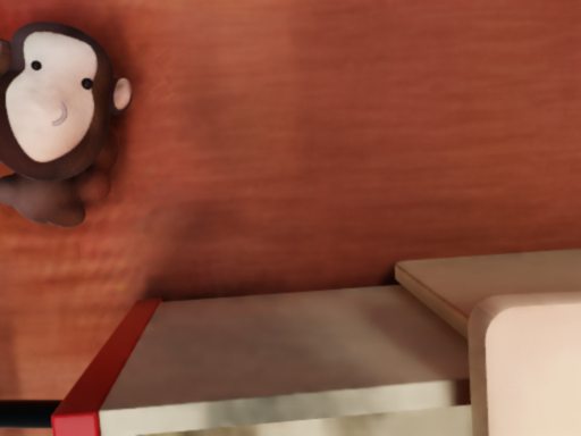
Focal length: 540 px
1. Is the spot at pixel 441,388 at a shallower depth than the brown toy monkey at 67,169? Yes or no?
yes
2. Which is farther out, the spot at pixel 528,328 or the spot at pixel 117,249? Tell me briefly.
That's the spot at pixel 117,249.
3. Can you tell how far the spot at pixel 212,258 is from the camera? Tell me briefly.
Roughly 19.4 cm from the viewpoint.
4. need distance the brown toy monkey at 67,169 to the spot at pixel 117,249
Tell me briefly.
4.0 cm
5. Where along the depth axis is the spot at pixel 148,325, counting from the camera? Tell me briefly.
Close to 16.3 cm.
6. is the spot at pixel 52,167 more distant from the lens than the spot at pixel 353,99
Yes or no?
no
